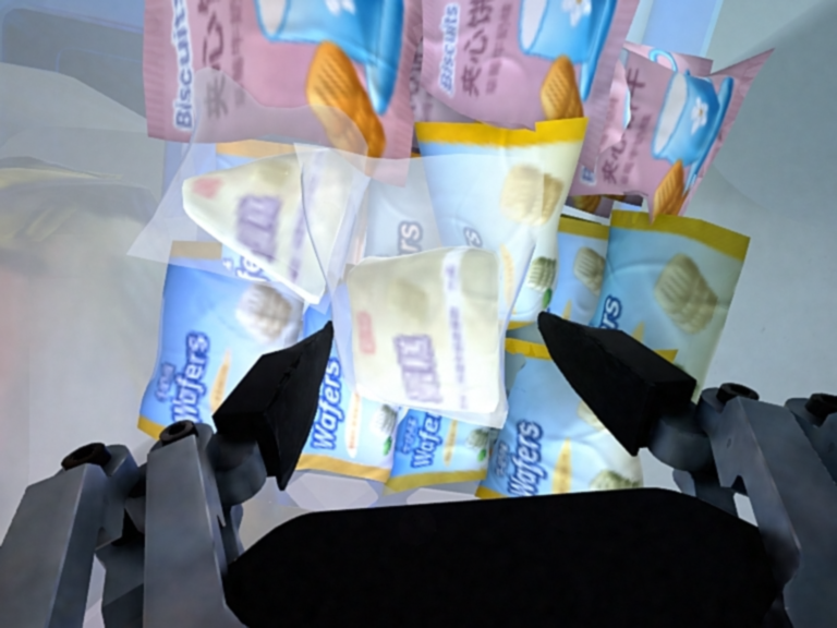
Question: Depth reading at the pink snack packet at (669, 157) in cm? Don't use digits.
Answer: fourteen centimetres

Question: In the gripper's frame of reference, is the pink snack packet at (669, 157) up or down from the jaws' axis, and how much in cm? Don't use digits.
Answer: up six centimetres

Question: How far sideways must you move the gripper to be aligned with the pink snack packet at (669, 157) in cm? Don't use digits.
Answer: right eleven centimetres

Question: What planar nudge makes the fingers point straight at the point at (615, 136) in cm? Don't use digits.
Answer: right nine centimetres and up seven centimetres

Question: Where is the point at (180, 71) vertically relative to where my hand is pointing, in the wrist camera image in cm? Don't use digits.
Answer: up nine centimetres

Question: how far ahead of the gripper tips is the point at (615, 136) along its axis
In cm, please. Don't use digits.
Answer: four centimetres

Question: Side offset from my fingertips to the point at (180, 71) in cm? Don't use digits.
Answer: left ten centimetres

Question: Hey, is the point at (616, 167) within 20 centimetres of your fingertips right now? Yes or no?
Answer: yes

